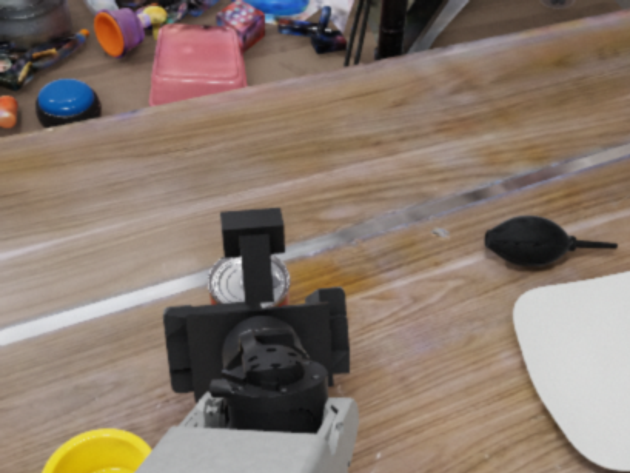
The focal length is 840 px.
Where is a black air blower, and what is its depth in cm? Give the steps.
Position in the image: (522, 248)
Opposite edges: (483, 241), (591, 241)
Span in the image = 591 − 483 = 108 px
Real span ≈ 11.5 cm
Depth = focal length × real span / span in the image = 840 × 11.5 / 108 = 89.4 cm
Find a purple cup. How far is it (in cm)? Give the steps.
Position in the image: (111, 36)
Opposite edges: (98, 40), (139, 19)
Span in the image = √((139 − 98)² + (40 − 19)²) = 46 px
Real span ≈ 7.2 cm
Depth = focal length × real span / span in the image = 840 × 7.2 / 46 = 131.5 cm
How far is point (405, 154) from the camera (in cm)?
97.0
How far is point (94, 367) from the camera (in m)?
0.750
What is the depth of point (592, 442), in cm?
73.0
